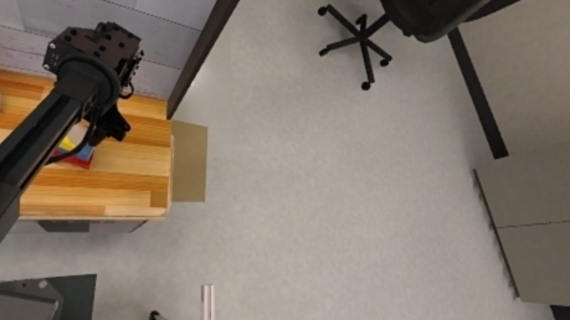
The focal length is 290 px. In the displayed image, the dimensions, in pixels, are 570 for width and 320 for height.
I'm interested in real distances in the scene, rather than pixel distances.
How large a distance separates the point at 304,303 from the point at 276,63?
1.180 m

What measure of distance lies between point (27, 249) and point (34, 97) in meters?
0.588

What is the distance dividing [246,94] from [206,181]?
1.635 ft

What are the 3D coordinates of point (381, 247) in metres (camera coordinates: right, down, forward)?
(0.483, 0.444, 1.608)

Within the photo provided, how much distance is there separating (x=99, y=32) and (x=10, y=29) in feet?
0.913

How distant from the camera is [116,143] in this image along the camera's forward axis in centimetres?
50.9

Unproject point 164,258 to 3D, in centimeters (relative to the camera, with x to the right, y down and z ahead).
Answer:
(-42.4, 34.2, 98.8)

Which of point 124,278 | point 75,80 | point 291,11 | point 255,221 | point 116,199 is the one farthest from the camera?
point 291,11

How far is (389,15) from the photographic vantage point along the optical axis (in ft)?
5.023

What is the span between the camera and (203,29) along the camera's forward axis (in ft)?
1.340

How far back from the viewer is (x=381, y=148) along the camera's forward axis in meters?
1.876

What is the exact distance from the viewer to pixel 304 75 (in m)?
1.693

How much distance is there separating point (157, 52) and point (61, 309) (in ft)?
1.343

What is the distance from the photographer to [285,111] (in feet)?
4.982

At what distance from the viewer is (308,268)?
4.315 ft

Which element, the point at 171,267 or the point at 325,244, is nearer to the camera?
the point at 171,267

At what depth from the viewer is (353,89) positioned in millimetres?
1906

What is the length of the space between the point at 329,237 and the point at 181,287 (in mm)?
715

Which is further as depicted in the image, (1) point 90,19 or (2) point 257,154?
(2) point 257,154

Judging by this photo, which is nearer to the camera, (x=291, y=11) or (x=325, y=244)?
(x=325, y=244)

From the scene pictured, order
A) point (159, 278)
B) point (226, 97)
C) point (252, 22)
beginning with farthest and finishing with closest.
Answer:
point (252, 22) > point (226, 97) > point (159, 278)

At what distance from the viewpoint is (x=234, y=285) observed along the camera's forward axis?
1.104m

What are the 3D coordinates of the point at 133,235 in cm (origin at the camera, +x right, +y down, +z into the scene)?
(-52.2, 25.6, 95.0)
